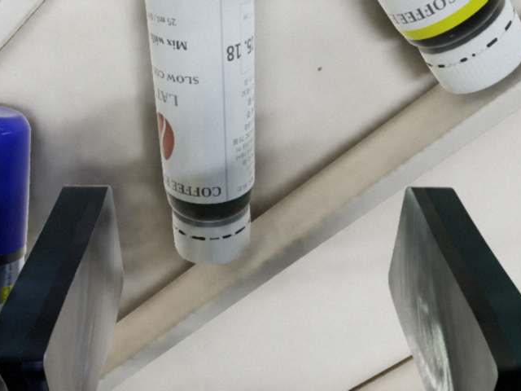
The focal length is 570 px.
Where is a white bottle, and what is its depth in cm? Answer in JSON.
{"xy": [221, 40], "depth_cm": 11.9}
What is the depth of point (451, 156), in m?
0.164
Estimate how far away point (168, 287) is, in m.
0.183
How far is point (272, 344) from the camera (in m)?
0.203
